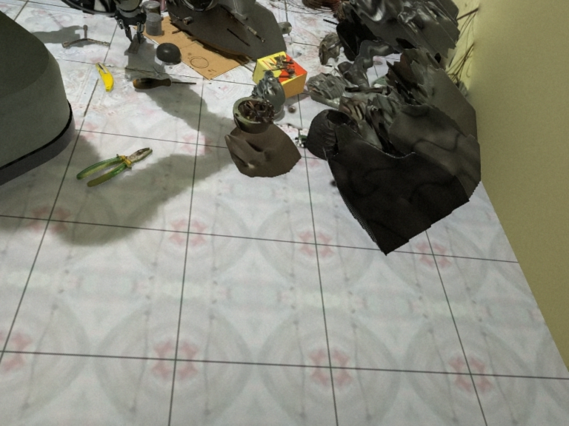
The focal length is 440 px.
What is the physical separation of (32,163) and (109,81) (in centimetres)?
41.2

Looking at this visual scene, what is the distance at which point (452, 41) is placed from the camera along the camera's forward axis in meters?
1.510

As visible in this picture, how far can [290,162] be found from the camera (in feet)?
4.023

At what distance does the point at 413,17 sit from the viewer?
1.450m

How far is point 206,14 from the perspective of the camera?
1435 mm

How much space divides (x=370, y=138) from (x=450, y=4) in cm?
59.6

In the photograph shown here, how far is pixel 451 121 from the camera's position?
1327 mm

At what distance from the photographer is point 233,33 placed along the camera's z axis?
1.437 metres

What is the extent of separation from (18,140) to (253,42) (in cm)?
82.7

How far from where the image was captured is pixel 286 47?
1.602 meters

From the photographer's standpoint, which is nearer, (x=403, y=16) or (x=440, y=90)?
(x=440, y=90)

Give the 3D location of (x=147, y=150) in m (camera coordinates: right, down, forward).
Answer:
(-0.364, -0.166, 1.179)

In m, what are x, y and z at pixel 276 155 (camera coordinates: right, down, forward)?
(-0.021, -0.153, 1.183)

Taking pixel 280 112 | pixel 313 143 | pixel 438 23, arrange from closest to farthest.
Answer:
pixel 313 143
pixel 280 112
pixel 438 23

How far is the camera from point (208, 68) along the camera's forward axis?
1.458m

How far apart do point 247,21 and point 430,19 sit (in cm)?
59.0

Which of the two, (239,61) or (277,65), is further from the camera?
(239,61)

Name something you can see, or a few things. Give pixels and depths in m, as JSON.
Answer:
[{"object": "brown cardboard sheet", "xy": [224, 61], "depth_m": 1.498}, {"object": "brown housing", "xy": [280, 158], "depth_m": 1.193}, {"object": "engine", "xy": [421, 66], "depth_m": 1.348}]
